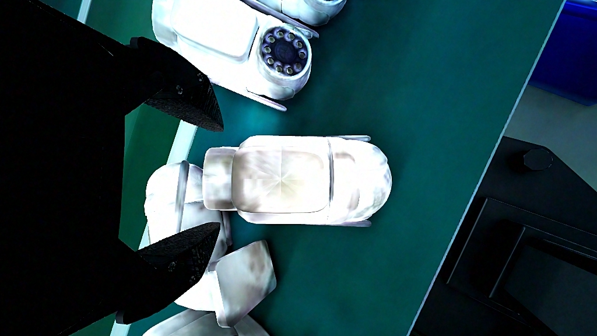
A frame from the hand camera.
(1) how far left or right do the fingers have to go to be in line with the point at (278,92)
Tell me briefly.
Solution: Just about 45 millimeters to the right.
(2) lateral offset of the point at (339,13) from the gripper fingers? Answer in a sentence.
Solution: I'd say 116 millimeters to the right.
(3) If the gripper moves 100 millimeters in the direction it points, is it still short of the point at (339,13), or not? Write 1 for yes and 0 for no.
Solution: 0
(4) In 3D, how far are the fingertips from the point at (423,255)? Answer in a sentence.
Solution: I'd put it at 220 millimeters.
(5) Give the along-axis distance from the fingertip plane to the point at (278,92). Tell me briefly.
Solution: 40 millimeters along the approach axis.
(6) State the up/down offset of the point at (278,92) from the gripper's pointing line in the gripper's own frame. Answer in a sentence.
Solution: Shift 95 millimeters up to line up.
